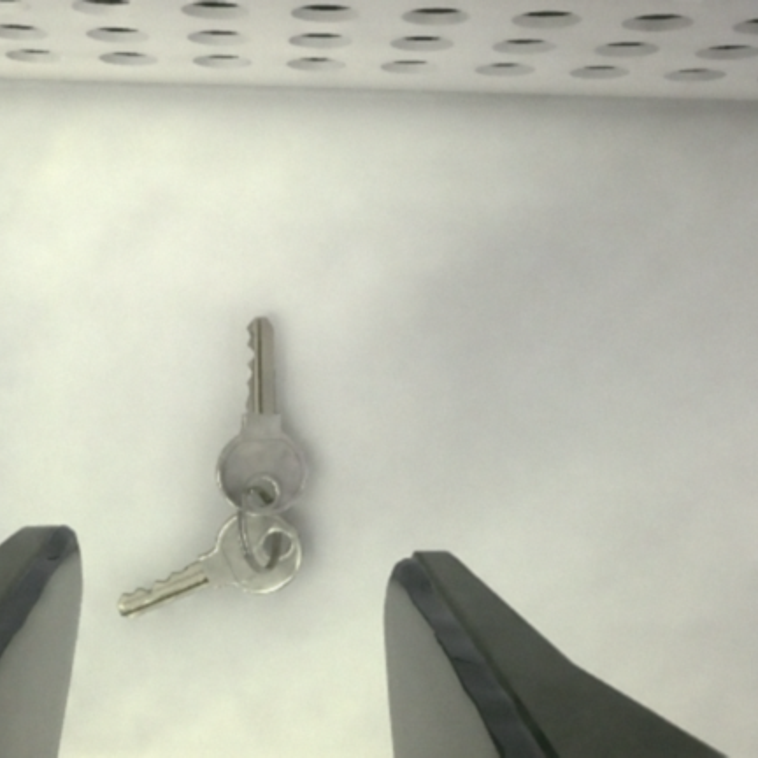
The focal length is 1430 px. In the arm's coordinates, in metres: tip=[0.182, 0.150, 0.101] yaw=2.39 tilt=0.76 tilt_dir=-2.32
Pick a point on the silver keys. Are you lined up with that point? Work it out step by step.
Silver keys: pixel (260, 441)
Where the gripper would land if it went straight down: (243, 406)
Gap right in the picture ≈ 0.003 m
Gap up in the picture ≈ -0.005 m
Picture right, in the arm's axes = (cos(yaw), sin(yaw)) = (cos(2.39), sin(2.39)) = (-0.731, 0.683)
Picture up, in the arm's axes = (-sin(yaw), cos(yaw)) = (-0.683, -0.731)
Move = gap right * picture right + gap up * picture up = 0.003 * (-0.731, 0.683) + (-0.005) * (-0.683, -0.731) = (0.001, 0.006) m
Target = tip + move = (0.182, 0.150) + (0.001, 0.006) = (0.183, 0.156) m
Distance to move = sqrt(0.001^2 + 0.006^2) = 0.006 m
Lined up (within 0.02 m)? 0.006 < 0.02, so yes
